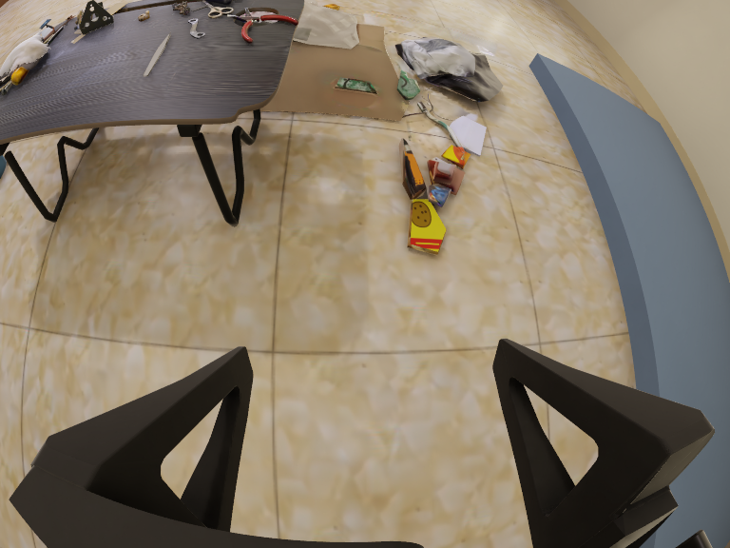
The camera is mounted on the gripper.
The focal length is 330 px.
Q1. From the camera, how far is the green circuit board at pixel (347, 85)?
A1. ~28.2 inches

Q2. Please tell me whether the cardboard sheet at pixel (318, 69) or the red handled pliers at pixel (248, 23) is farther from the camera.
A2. the cardboard sheet

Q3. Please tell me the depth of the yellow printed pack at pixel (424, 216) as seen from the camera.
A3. ~24.0 inches

